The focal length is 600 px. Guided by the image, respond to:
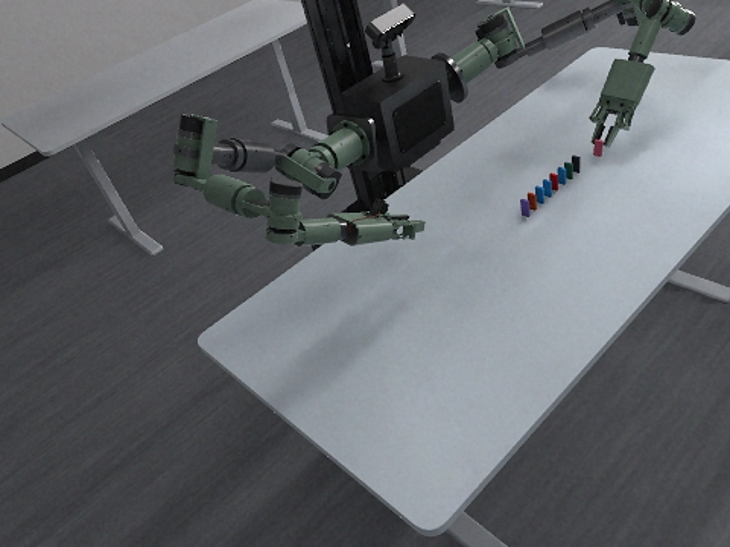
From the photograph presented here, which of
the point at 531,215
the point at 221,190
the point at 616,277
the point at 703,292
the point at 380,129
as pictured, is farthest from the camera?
the point at 703,292

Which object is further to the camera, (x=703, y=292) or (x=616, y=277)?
(x=703, y=292)

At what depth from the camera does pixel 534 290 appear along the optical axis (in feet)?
4.02

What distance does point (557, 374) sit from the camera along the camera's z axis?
105.8cm

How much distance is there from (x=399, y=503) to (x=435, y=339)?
34.8 cm

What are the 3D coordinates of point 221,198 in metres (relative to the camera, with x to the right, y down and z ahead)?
(-0.264, -0.138, 1.100)

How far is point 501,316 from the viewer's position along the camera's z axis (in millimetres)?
1192

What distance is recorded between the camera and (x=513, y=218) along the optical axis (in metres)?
1.42

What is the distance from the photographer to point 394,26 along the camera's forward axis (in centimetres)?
158.2

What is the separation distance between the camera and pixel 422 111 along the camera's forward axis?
68.21 inches

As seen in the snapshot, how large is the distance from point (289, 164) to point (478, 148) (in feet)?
1.83

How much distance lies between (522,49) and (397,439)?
1.37 meters

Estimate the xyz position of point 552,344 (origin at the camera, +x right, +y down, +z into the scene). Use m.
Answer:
(0.350, 0.132, 1.111)

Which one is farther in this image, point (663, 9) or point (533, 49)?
point (533, 49)

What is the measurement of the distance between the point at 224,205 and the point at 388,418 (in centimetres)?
49.1

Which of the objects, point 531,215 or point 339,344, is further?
point 531,215

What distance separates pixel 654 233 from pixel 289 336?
0.81 metres

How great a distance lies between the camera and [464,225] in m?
1.44

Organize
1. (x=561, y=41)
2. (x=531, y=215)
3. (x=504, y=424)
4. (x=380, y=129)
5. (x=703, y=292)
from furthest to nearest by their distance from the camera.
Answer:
1. (x=703, y=292)
2. (x=561, y=41)
3. (x=380, y=129)
4. (x=531, y=215)
5. (x=504, y=424)

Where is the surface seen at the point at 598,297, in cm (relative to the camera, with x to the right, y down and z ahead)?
(46.0, 4.7, 117.3)

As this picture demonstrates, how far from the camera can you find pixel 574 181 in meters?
1.48

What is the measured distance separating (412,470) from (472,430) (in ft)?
0.40

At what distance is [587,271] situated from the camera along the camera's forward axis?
48.53 inches
